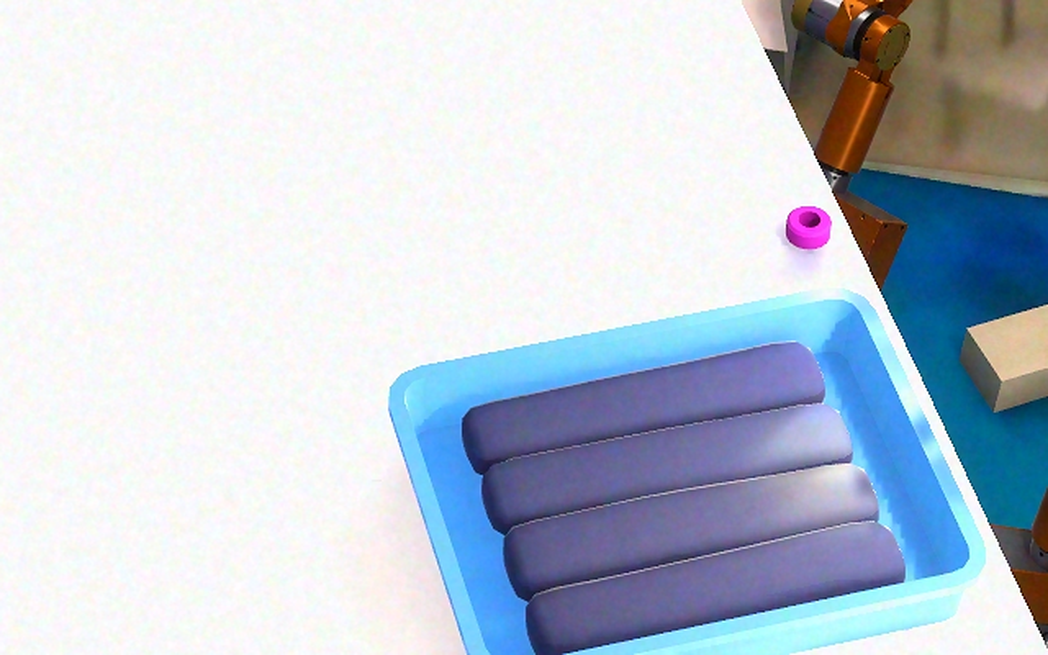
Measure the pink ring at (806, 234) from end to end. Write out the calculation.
Real size ≈ 3.2 cm
Opposite edges: (786, 227), (831, 227)
Size in pixels = 831 − 786 = 45 px
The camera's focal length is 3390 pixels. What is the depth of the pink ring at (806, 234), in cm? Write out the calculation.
Depth = focal length × real size ÷ size in pixels = 3390 × 3.2 ÷ 45 = 241.1 cm
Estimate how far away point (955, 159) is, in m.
3.125
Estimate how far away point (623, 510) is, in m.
2.167
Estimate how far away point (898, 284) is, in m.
3.037
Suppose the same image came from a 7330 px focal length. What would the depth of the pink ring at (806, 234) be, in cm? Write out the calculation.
Depth = focal length × real size ÷ size in pixels = 7330 × 3.2 ÷ 45 = 521.2 cm
